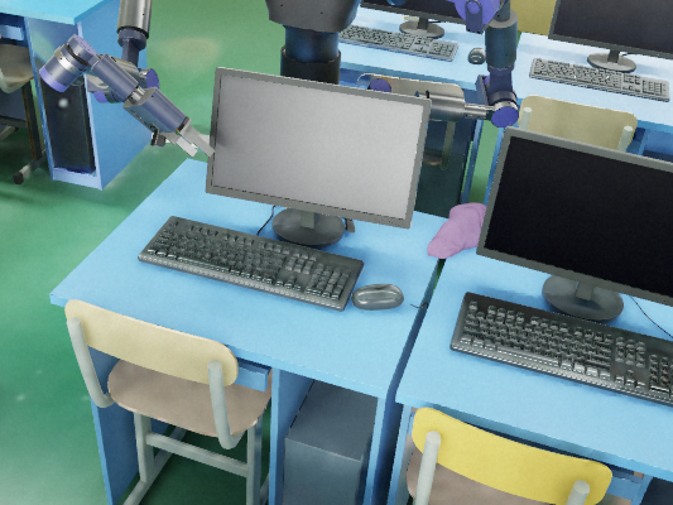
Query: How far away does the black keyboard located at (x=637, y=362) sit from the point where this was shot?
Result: 1.48 meters
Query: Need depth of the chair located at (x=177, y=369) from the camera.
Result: 1.55 meters
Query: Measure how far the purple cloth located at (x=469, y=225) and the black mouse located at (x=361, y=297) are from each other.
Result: 0.36 meters
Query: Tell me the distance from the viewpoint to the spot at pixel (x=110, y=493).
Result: 2.02 meters
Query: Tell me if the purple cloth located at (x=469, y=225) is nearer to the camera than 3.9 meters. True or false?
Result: true
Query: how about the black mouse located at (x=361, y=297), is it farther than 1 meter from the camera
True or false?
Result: true
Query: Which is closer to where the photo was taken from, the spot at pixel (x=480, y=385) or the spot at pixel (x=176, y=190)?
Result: the spot at pixel (x=480, y=385)
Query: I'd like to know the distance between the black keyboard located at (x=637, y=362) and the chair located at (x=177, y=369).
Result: 0.88 meters
